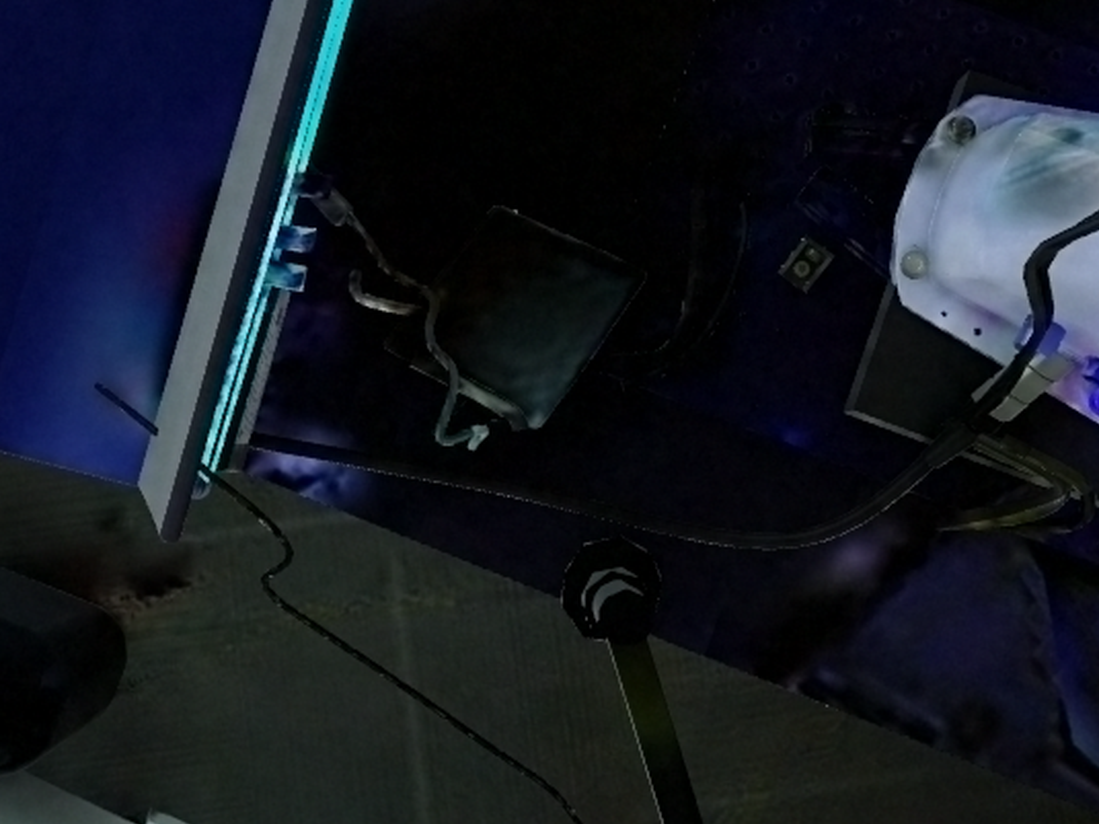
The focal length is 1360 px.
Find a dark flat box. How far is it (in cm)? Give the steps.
Position in the image: (559, 286)
Endpoints: (458, 252), (593, 353)
Span in pixels = sqrt((593 - 458)^2 + (353 - 252)^2) = 169 px
Real span: about 10.2 cm
Distance = focal length * real span / span in pixels = 1360 * 10.2 / 169 = 82.1 cm
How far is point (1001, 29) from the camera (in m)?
0.862
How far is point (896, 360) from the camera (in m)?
0.791
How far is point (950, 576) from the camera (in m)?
0.838
